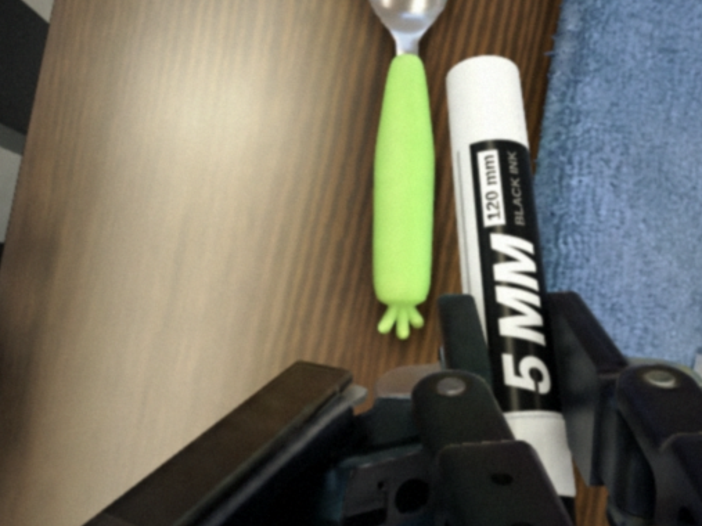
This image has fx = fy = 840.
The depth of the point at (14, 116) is 53.4 centimetres.
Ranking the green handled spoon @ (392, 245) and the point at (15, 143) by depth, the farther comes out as the point at (15, 143).
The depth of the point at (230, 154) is 31.0 centimetres.
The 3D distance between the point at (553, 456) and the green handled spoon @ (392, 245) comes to 14.6 centimetres.
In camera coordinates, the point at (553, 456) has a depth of 14.7 centimetres.
